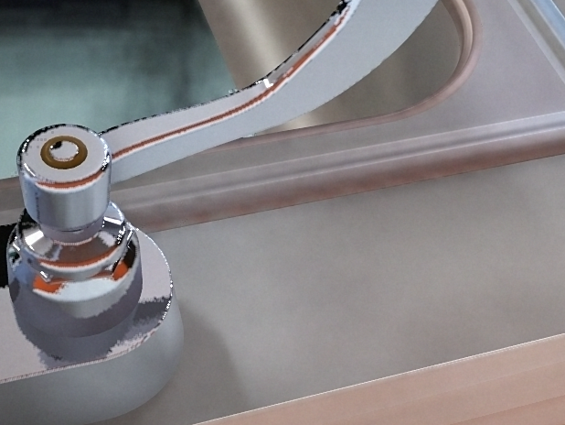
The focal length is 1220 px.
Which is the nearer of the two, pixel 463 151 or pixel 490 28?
pixel 463 151

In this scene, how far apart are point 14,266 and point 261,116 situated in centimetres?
6.7

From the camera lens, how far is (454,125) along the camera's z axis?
38.2 centimetres

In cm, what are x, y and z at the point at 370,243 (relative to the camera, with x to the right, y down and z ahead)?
(2.5, 0.9, 34.9)

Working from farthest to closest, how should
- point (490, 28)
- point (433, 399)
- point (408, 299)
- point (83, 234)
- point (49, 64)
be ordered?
point (49, 64), point (490, 28), point (408, 299), point (83, 234), point (433, 399)

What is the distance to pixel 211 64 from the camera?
1.858 feet

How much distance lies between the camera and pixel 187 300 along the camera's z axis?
13.01 inches

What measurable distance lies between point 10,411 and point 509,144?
0.17 m

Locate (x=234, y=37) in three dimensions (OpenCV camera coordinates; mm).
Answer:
(-23, -83, 579)

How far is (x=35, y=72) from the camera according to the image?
21.87 inches

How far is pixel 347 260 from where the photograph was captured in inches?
13.54

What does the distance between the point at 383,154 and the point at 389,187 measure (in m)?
0.01

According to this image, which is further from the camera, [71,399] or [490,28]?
[490,28]

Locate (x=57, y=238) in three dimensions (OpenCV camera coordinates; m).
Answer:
(-0.051, 0.006, 0.280)

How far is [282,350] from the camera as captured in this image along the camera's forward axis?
1.055 ft

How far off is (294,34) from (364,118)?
0.629 ft

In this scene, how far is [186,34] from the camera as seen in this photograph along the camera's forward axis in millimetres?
579

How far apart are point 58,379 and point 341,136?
0.13 metres

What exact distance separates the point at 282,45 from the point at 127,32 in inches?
2.92

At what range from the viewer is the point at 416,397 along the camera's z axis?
193 millimetres

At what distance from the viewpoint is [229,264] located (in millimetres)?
340

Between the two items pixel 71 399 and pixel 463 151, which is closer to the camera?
pixel 71 399

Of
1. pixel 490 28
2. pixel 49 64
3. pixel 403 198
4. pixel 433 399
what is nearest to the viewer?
pixel 433 399
